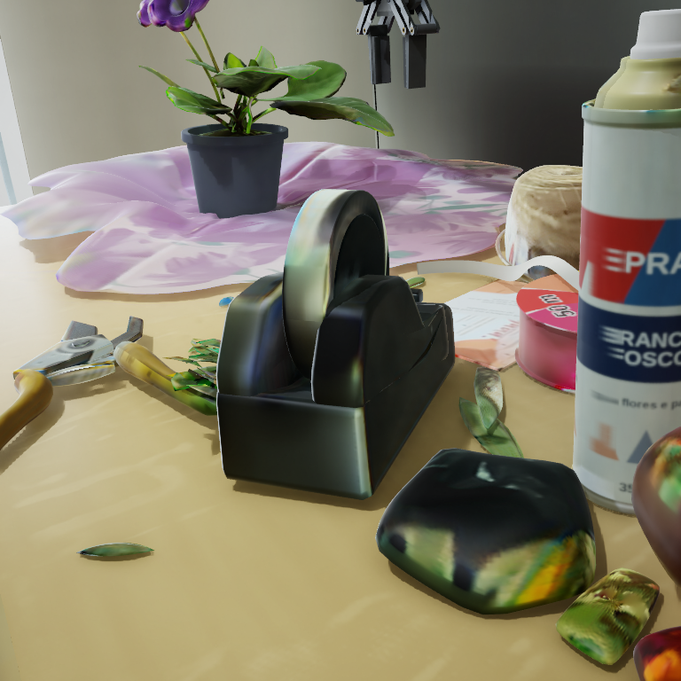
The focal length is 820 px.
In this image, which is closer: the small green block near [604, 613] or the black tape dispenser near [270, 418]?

The small green block, I think.

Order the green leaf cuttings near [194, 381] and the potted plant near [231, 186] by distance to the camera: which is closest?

The green leaf cuttings sits closer.

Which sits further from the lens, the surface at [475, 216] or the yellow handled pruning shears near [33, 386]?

It would be the surface at [475, 216].

